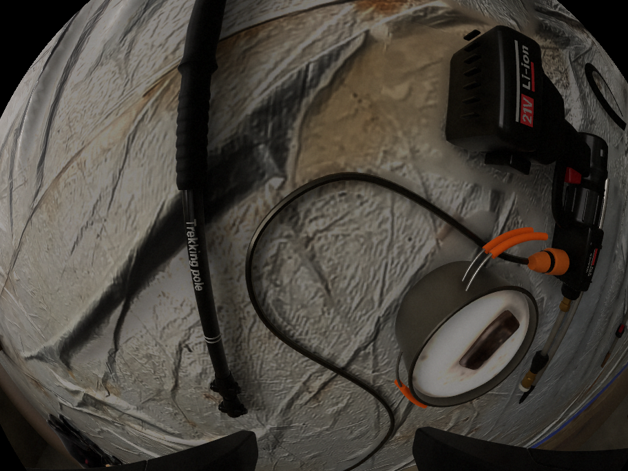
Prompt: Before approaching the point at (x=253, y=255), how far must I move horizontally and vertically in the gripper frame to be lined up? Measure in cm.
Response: Left 5.8 centimeters, then up 6.3 centimeters.

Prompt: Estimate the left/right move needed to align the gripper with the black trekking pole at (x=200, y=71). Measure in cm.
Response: Left 8.8 centimeters.

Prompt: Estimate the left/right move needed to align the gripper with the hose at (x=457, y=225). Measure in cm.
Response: Right 10.2 centimeters.

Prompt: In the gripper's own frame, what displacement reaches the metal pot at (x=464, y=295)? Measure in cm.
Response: Right 9.1 centimeters, then up 3.4 centimeters, then forward 8.6 centimeters.

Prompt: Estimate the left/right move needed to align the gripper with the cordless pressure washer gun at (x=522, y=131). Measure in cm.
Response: Right 10.8 centimeters.

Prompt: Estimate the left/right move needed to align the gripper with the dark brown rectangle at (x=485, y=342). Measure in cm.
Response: Right 12.1 centimeters.

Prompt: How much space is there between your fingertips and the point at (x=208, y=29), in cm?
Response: Approx. 23.8 centimeters.

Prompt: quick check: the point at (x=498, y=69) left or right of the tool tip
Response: Right.

